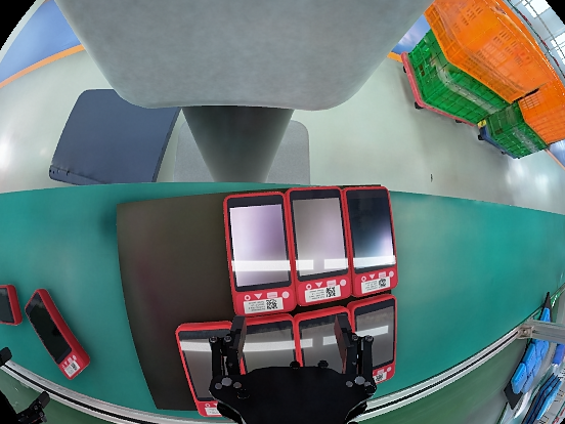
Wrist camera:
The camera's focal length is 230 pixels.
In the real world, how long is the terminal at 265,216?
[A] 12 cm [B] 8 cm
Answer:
A
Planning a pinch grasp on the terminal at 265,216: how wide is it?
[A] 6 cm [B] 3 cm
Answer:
A
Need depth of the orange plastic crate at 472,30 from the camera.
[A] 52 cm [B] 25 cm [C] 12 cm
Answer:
A
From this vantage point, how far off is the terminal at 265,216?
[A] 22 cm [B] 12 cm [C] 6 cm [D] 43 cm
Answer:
A
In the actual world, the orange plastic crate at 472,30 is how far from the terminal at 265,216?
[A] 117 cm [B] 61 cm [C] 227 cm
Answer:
A
